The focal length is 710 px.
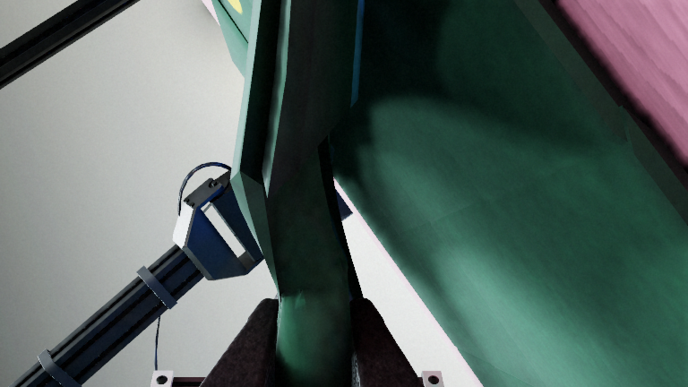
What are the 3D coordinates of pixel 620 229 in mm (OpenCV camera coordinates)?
(41, 5, 106)

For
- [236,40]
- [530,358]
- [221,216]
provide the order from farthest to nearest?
[221,216], [236,40], [530,358]

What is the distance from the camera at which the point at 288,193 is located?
0.098 m

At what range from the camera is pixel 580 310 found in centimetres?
14.7

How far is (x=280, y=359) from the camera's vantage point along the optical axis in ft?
0.368

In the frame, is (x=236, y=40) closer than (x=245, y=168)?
No

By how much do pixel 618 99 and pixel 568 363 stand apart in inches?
4.35

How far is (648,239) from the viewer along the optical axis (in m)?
0.100

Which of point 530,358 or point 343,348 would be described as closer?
point 343,348

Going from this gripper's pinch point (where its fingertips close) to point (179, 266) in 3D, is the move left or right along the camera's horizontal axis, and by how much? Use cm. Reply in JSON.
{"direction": "left", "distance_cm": 15.5}

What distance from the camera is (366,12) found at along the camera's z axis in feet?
0.490

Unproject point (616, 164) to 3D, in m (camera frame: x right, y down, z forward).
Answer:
(0.036, -0.004, 0.094)

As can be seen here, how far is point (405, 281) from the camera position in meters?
0.423

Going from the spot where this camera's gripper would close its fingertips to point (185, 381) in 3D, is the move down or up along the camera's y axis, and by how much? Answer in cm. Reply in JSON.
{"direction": "down", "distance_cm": 7.0}

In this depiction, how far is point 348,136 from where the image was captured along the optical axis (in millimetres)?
261

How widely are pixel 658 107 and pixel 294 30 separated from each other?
0.045 metres

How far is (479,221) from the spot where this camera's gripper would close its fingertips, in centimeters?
6.1

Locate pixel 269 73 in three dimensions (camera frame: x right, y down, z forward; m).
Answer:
(-0.009, -0.014, 0.083)

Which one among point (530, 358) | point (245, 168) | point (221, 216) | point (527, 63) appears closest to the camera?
point (245, 168)

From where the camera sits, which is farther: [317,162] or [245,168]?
[317,162]

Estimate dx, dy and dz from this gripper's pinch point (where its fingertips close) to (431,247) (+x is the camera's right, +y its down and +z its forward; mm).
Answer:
(36, -7, 122)

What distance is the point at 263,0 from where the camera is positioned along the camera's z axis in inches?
3.21

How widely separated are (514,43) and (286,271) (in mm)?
47

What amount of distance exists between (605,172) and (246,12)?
0.183 meters

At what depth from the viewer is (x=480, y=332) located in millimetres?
272

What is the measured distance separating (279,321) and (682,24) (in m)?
0.072

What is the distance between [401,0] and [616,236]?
55 mm
